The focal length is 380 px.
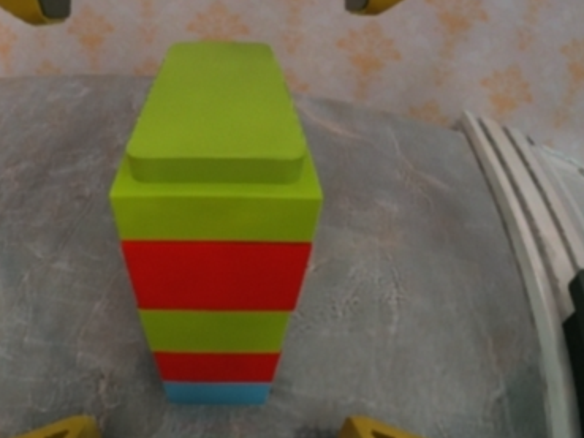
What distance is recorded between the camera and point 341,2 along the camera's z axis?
301 millimetres

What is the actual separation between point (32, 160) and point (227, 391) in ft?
0.631

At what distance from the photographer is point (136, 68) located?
14.29 inches

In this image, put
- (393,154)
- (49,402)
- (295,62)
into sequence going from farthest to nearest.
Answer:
(295,62)
(393,154)
(49,402)

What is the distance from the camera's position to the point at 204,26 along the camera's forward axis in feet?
1.078

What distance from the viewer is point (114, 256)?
149 millimetres

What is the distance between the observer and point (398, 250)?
0.177m

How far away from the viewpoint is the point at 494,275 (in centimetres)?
17.6

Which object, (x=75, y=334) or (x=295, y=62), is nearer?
(x=75, y=334)

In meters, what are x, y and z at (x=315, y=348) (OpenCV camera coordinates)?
(0.010, 0.047, 0.132)

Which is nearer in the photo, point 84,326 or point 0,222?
point 84,326

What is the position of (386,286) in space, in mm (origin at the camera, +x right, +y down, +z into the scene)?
(42, 28, 160)

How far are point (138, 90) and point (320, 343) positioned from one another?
0.246m

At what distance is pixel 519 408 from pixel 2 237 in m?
0.248

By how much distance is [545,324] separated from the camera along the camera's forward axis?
0.163 meters

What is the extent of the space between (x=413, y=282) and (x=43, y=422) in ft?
0.521

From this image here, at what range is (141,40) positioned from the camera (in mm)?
341
